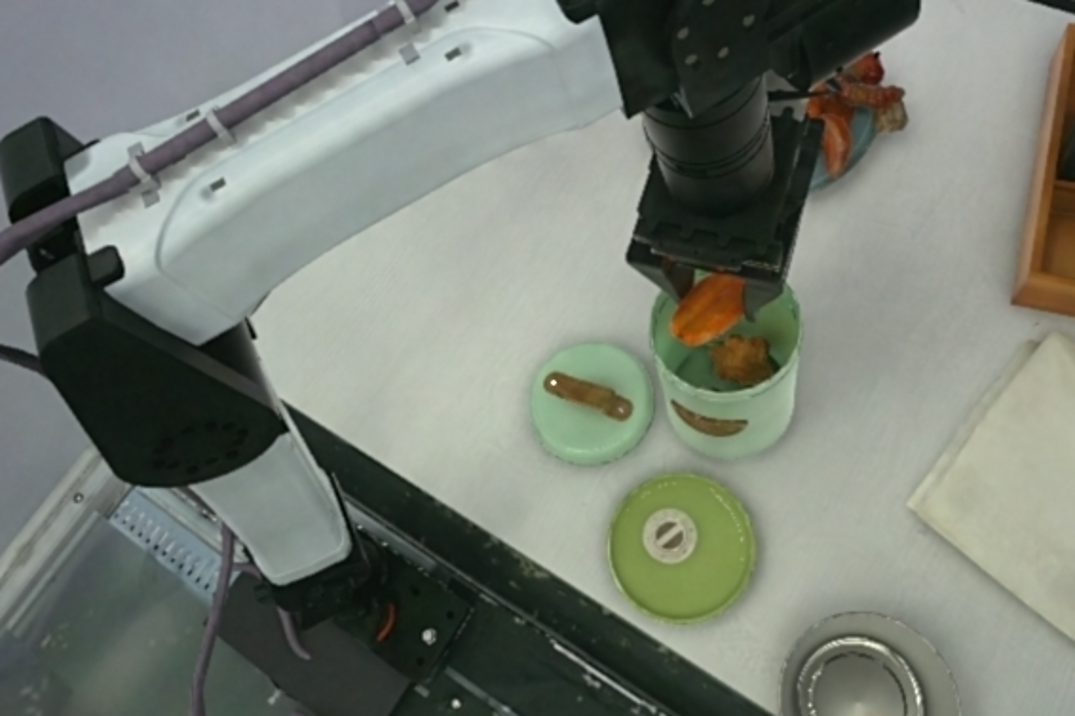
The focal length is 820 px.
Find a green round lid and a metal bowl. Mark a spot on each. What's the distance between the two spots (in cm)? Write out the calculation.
Green round lid: at (696, 559), depth ≈ 64.2 cm
Metal bowl: at (906, 686), depth ≈ 58.6 cm
Difference across the image ≈ 16.4 cm
Depth difference = 64.2 − 58.6 = 5.6 cm
Straight-line distance = √(difference across the image² + depth difference²) = √(16.4² + 5.6²) = 17.3 cm
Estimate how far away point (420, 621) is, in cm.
64.3
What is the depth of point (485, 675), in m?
0.641
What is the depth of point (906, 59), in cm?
80.2
